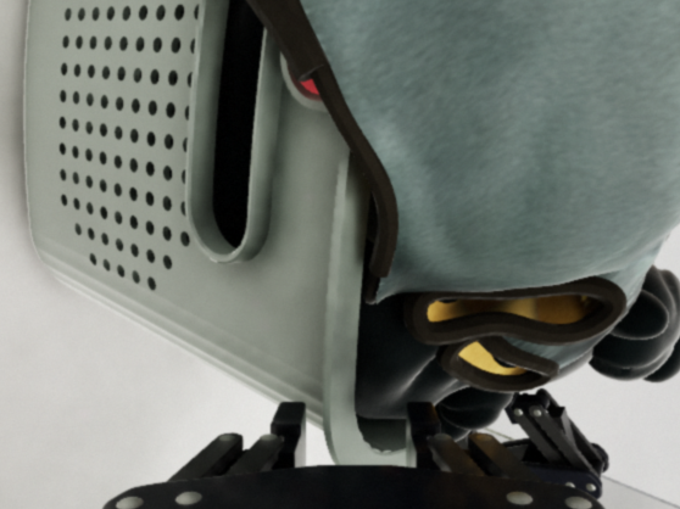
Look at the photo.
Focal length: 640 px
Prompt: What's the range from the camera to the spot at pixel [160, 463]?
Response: Around 390 millimeters.

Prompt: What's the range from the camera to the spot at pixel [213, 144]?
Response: Around 203 millimeters.

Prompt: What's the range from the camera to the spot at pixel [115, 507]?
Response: Around 114 millimeters.

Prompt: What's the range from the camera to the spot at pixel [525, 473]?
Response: Around 136 millimeters.

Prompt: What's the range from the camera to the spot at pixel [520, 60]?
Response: Around 147 millimeters.

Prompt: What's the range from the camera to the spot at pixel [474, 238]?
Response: Around 154 millimeters.

